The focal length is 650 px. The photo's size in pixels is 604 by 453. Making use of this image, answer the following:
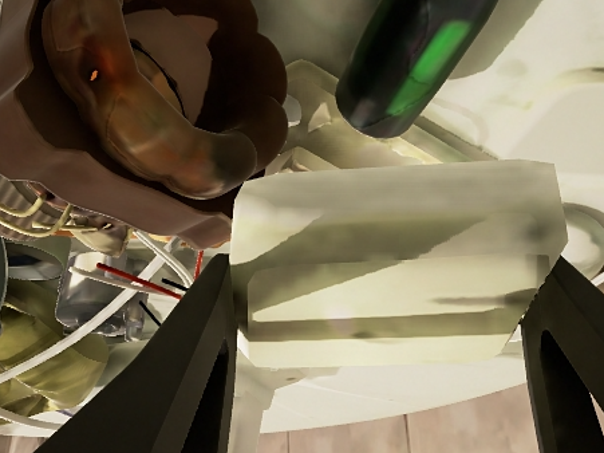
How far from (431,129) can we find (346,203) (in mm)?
177

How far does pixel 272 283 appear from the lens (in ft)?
0.327

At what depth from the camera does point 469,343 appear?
4.80 inches

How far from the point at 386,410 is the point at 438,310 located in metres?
0.582

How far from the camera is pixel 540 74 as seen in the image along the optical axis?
23.2cm

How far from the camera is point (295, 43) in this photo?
223 millimetres

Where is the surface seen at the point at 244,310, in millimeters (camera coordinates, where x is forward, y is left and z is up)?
(111, 10, -14)

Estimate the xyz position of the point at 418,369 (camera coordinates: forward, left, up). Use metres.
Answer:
(0.538, -0.097, -0.118)

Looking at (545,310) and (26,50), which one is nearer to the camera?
(545,310)

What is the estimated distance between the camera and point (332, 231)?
0.302 feet

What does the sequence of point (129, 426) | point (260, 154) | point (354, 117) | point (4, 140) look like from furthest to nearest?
point (354, 117)
point (260, 154)
point (4, 140)
point (129, 426)

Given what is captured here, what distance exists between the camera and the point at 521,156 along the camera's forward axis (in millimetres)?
275

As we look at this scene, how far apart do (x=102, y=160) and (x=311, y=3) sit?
9.1 cm

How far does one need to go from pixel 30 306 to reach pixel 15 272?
3.5 cm

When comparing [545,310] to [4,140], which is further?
[4,140]

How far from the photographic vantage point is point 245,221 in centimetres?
9.7

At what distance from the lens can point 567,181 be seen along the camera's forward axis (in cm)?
29.1
